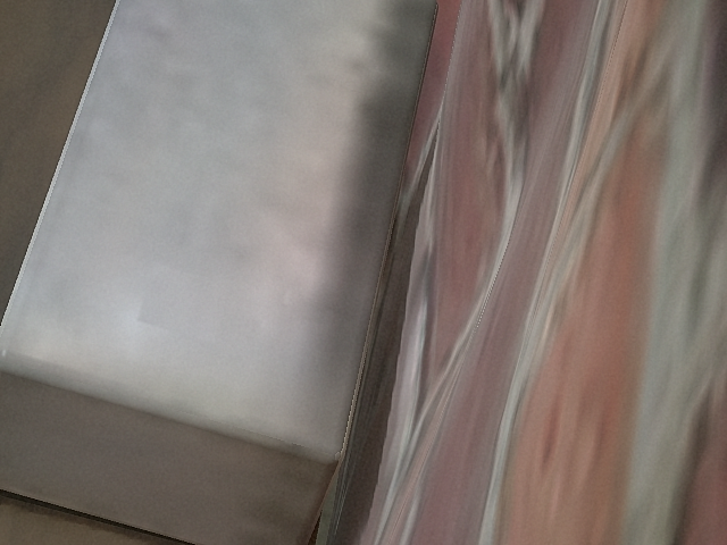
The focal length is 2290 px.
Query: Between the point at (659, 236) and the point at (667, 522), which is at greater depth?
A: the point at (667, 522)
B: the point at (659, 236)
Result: B: the point at (659, 236)
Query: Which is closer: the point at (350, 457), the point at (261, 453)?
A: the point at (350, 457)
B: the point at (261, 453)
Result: B: the point at (261, 453)
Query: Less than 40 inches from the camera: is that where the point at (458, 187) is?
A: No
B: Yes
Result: B: Yes
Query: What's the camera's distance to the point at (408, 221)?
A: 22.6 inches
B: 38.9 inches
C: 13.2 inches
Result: A: 22.6 inches
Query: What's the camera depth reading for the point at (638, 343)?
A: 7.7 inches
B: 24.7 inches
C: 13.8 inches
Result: A: 7.7 inches
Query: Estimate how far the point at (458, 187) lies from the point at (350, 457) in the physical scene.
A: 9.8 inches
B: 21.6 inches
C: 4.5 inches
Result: C: 4.5 inches
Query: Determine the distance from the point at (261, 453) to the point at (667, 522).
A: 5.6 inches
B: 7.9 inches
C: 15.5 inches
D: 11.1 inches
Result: D: 11.1 inches
